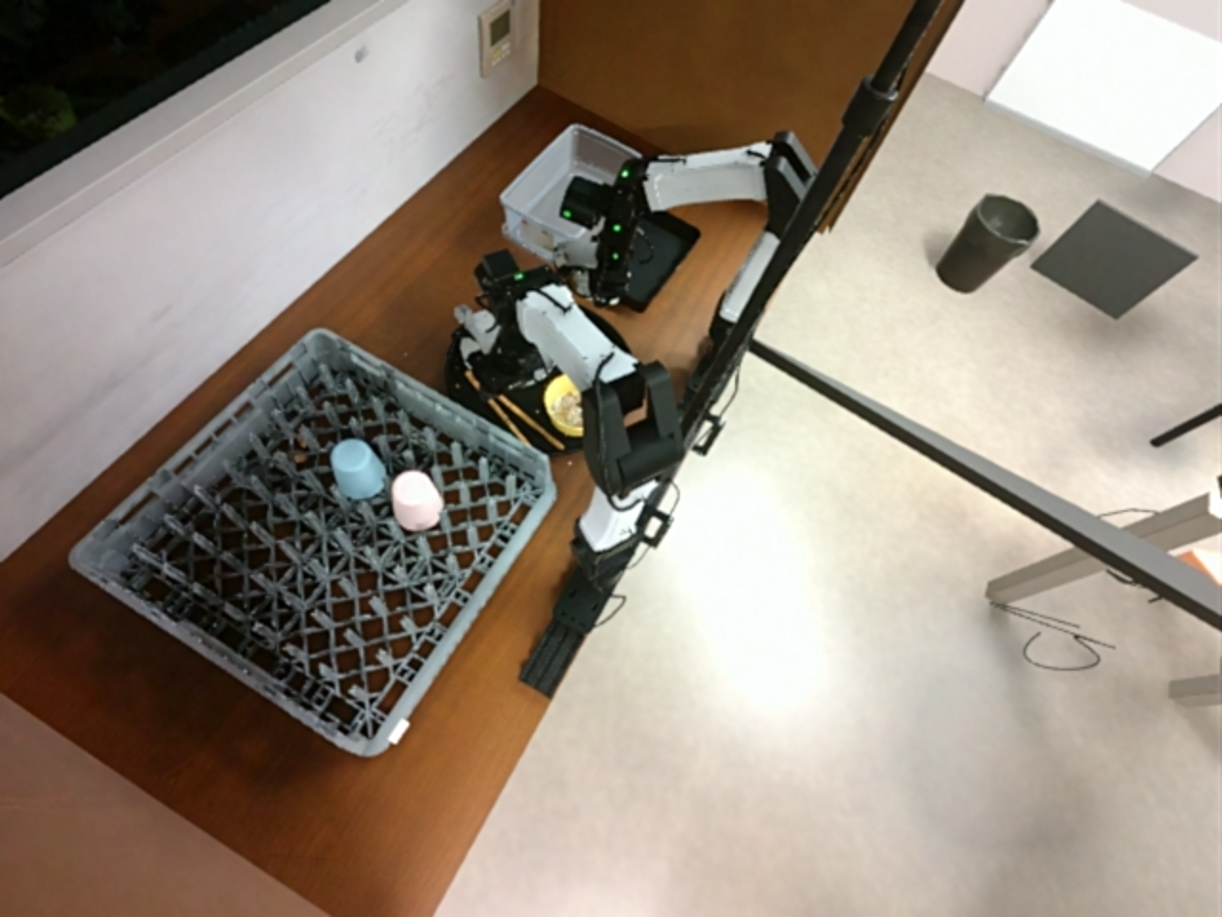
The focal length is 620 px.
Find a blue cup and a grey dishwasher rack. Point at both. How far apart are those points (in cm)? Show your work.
Blue cup: pixel (354, 470), depth ≈ 93.3 cm
Grey dishwasher rack: pixel (109, 541), depth ≈ 87.4 cm
Offset across the image ≈ 33.7 cm
Depth offset = 93.3 - 87.4 = 5.9 cm
Distance = √(offset across the image² + depth offset²) = √(33.7² + 5.9²) = 34.2 cm
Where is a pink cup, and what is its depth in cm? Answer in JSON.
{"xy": [415, 486], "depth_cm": 93.2}
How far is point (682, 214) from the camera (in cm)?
145.2
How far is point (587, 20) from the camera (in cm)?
139.9
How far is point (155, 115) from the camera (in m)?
0.833
